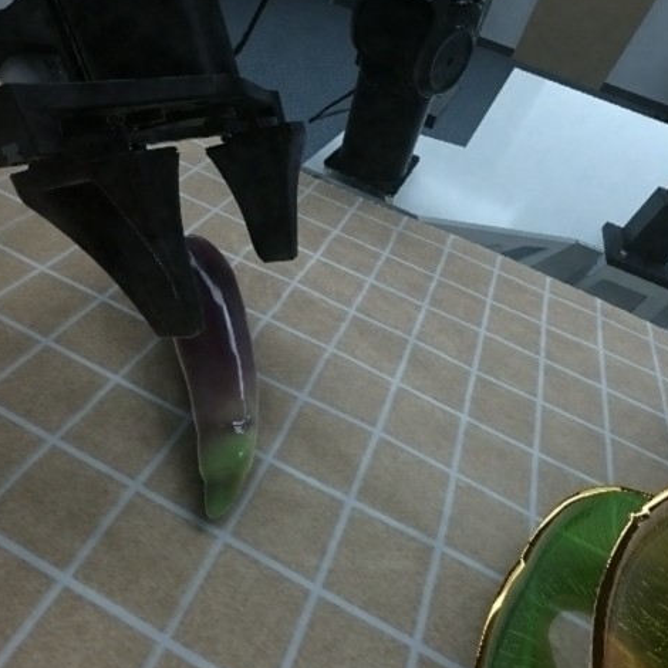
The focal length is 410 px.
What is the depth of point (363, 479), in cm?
21.6
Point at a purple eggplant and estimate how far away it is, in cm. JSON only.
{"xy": [223, 354], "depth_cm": 21.2}
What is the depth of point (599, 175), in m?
0.589
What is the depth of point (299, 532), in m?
0.196
